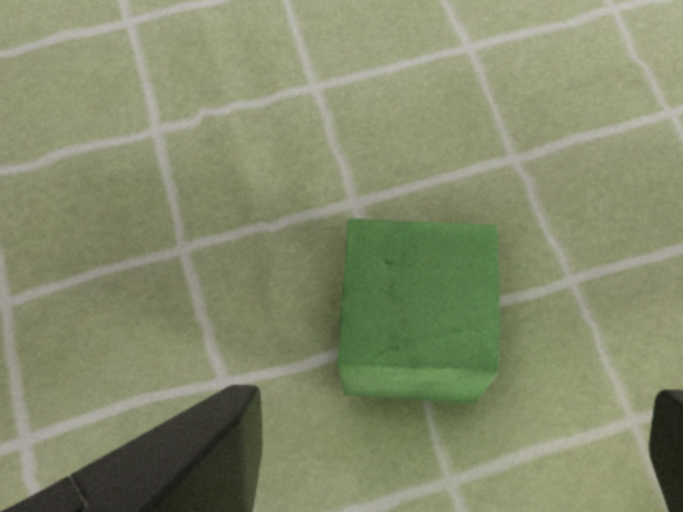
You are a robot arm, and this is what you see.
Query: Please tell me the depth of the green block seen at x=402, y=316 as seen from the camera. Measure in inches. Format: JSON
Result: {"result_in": 6.2}
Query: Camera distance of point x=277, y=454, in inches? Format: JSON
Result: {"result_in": 7.1}
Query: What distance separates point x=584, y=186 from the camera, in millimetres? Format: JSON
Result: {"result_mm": 206}
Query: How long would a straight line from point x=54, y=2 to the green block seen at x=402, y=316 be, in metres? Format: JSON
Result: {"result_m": 0.154}
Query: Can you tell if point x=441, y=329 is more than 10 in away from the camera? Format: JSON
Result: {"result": false}
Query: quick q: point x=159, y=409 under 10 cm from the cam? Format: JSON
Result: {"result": false}
